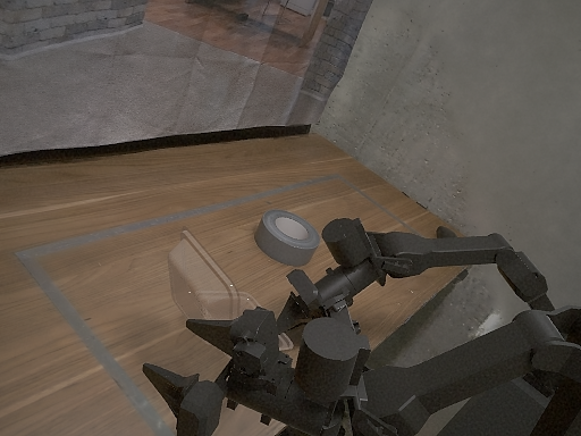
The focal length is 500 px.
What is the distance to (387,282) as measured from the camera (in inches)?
46.75

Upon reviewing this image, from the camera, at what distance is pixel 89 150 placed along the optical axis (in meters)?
1.082

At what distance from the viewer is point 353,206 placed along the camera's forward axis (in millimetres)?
1470

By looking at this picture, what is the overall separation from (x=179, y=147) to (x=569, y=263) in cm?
118.3

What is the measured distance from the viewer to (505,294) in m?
1.606

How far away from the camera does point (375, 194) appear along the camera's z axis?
161.5cm

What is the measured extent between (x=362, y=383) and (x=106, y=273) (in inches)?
19.59

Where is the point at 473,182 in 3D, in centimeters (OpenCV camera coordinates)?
(59.1, -11.5, 160.2)

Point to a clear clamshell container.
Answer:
[187,273]

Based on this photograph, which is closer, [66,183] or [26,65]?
[26,65]

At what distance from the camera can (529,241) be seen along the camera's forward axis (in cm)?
153.6

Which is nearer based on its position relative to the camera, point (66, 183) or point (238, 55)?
point (66, 183)

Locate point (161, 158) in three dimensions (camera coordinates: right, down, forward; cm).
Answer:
(-31.7, -14.7, 122.4)

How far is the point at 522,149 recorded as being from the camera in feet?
4.928

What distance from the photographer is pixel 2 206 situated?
0.854 meters

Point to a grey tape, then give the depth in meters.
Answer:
(284, 235), 1.062 meters

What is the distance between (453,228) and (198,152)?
881mm

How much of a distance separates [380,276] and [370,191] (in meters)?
0.807

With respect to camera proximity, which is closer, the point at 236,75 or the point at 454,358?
the point at 454,358
